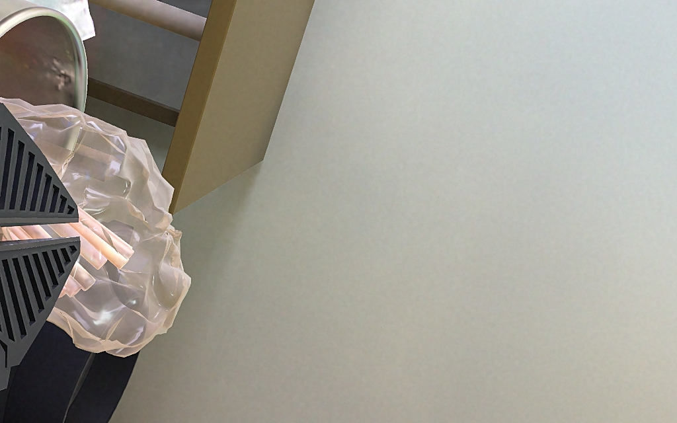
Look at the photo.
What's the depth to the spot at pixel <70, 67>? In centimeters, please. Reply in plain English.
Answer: The distance from the camera to the spot at pixel <70, 67> is 33.2 cm.
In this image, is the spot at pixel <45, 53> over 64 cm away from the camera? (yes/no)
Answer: no
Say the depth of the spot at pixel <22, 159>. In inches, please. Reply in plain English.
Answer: The spot at pixel <22, 159> is at a depth of 6.9 in.
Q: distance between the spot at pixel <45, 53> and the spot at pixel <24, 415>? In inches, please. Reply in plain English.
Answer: The distance of the spot at pixel <45, 53> from the spot at pixel <24, 415> is about 46.2 in.
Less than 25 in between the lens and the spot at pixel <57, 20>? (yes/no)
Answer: yes
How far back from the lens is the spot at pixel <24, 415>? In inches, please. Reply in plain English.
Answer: In this image, the depth of the spot at pixel <24, 415> is roughly 53.0 in.
